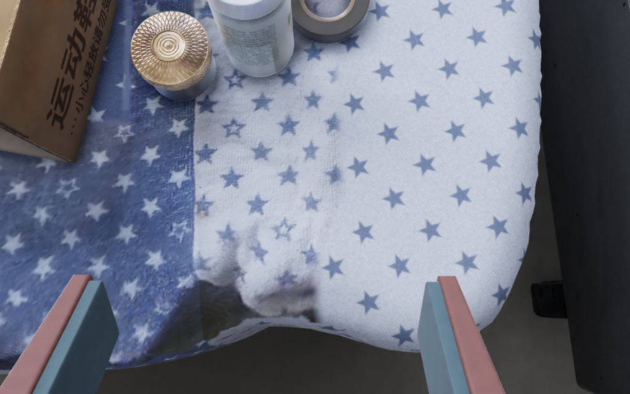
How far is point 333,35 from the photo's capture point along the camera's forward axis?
372 mm

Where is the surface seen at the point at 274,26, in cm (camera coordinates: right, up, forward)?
(-2.5, 10.2, 31.4)

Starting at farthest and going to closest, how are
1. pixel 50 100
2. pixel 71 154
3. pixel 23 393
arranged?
pixel 71 154 → pixel 50 100 → pixel 23 393

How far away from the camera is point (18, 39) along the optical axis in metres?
0.278

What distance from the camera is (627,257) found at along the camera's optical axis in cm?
48.1

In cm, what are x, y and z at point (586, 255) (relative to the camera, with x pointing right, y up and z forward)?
(28.7, -6.2, 55.1)

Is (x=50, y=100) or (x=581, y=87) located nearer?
(x=50, y=100)

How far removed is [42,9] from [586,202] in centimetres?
51.5

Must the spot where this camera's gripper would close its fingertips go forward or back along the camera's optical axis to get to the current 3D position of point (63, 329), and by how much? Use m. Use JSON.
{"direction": "back", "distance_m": 0.029}

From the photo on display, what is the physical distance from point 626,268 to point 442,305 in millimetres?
449

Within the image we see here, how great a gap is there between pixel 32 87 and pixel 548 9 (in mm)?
545

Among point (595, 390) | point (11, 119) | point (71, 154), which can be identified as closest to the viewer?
point (11, 119)

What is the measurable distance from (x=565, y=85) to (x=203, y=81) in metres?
0.411

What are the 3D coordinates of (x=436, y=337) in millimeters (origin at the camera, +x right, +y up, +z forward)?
(26, -31, 114)

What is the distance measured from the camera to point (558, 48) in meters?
0.581

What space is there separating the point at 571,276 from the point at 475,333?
1.782 ft

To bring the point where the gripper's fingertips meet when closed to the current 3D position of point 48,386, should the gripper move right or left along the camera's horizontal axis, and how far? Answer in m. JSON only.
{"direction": "left", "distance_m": 0.039}

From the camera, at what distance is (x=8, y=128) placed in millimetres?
284

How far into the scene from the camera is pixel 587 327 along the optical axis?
55.8cm

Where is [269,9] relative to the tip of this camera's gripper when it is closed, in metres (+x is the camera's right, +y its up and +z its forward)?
(-0.014, 0.125, 0.152)

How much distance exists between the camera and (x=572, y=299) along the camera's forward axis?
1.926 feet

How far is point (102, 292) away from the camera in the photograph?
0.125 metres

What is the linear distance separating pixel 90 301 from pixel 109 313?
0.038 feet

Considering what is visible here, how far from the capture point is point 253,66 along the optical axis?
1.179 ft

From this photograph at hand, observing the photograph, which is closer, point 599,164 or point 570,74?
point 599,164

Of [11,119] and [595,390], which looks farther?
[595,390]

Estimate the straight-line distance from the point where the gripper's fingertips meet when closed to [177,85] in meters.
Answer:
0.235
